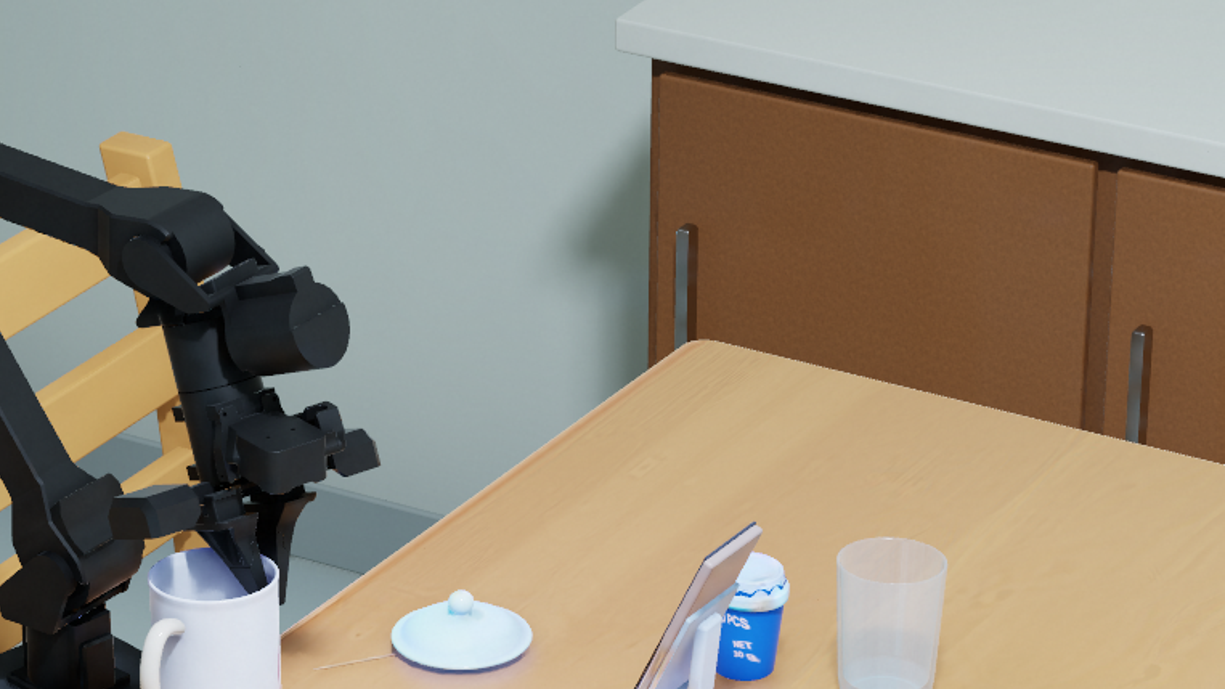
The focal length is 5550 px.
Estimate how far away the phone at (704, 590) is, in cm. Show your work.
True size ~ 12.8 cm
Endpoints: (642, 671), (756, 523)
Size in pixels = sqrt((756 - 642)**2 + (671 - 523)**2) = 187 px
Depth = focal length * true size / size in pixels = 5550 * 12.8 / 187 = 379.9 cm
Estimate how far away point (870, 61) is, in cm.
465.0
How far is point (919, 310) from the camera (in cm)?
473.0
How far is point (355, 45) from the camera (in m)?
5.438
